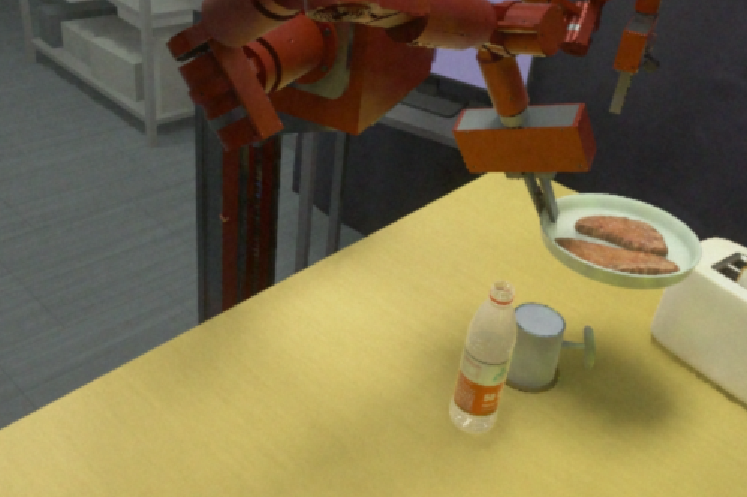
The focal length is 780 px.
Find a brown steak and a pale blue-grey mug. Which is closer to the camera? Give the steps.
Brown steak: pixel (629, 234), depth: about 105.0 cm
Pale blue-grey mug: pixel (536, 331), depth: about 117.1 cm
Depths: 105.0 < 117.1
Closer to the camera: brown steak
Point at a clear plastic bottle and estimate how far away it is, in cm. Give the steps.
Location: (469, 389)
Edge pixels: (462, 350), (510, 362)
Size in pixels = sqrt((510 - 462)^2 + (362 - 350)^2) = 49 px
Actual size: about 6.1 cm
Distance = focal length * actual size / size in pixels = 780 * 6.1 / 49 = 97.1 cm
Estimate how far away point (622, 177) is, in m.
1.988
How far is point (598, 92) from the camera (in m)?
1.953
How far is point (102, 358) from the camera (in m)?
2.110
